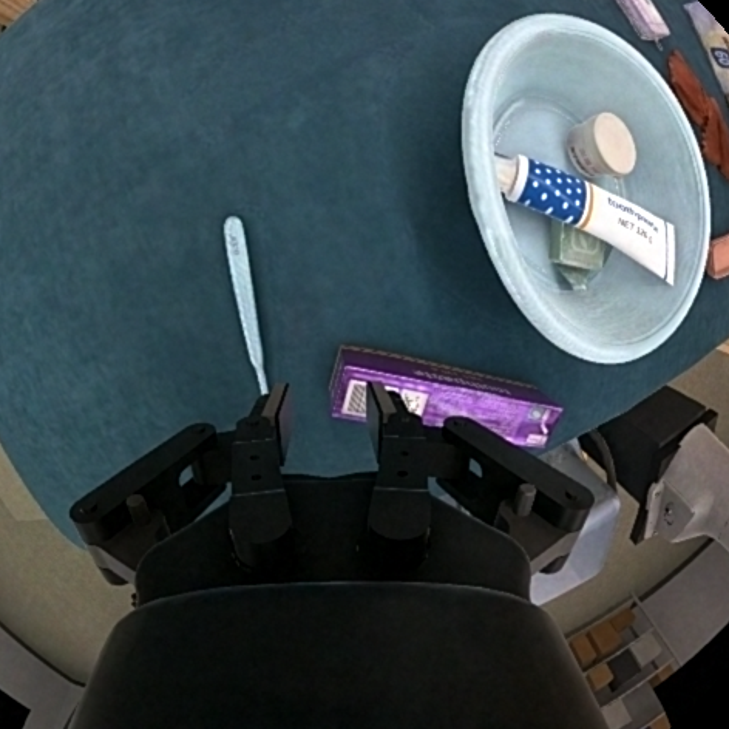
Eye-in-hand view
| farther one between the light blue toothbrush located at <249, 323> and the point at <538, 576> | the point at <538, 576> |
| the point at <322, 306>–the cylindrical container located at <579, 155> distance | 258 millimeters |
| the cylindrical container located at <579, 155> camera depth | 219 millimeters |
| depth of the point at <339, 181> | 229 millimeters |
| 3D dist the point at <334, 306> to the light blue toothbrush located at <249, 323> | 65 millimeters |
